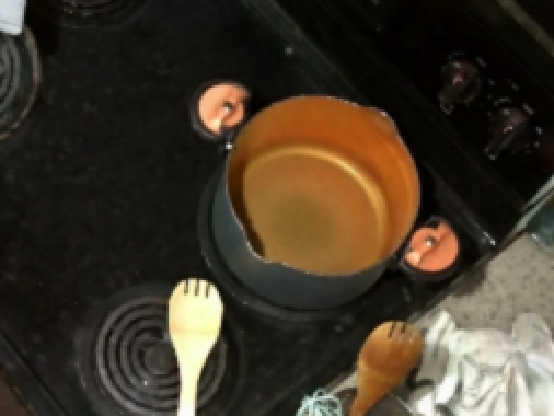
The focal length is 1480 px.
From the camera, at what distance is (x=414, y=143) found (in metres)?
1.861

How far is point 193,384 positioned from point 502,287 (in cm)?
42.9

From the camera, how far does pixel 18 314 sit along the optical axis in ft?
5.617

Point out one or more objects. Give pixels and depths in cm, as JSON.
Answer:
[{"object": "pot", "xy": [305, 167], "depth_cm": 183.6}]

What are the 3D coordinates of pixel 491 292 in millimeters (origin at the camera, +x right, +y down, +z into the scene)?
(264, 103, 1878)

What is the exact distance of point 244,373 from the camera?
173.4 centimetres

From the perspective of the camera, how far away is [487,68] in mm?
1656

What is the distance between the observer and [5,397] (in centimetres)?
176.1

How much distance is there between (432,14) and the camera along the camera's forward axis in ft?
5.488

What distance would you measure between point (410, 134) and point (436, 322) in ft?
0.765

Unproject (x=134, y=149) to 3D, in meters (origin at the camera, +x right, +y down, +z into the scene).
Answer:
(-0.175, -0.071, 1.821)

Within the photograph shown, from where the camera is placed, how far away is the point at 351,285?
66.78 inches

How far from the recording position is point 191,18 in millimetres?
1909
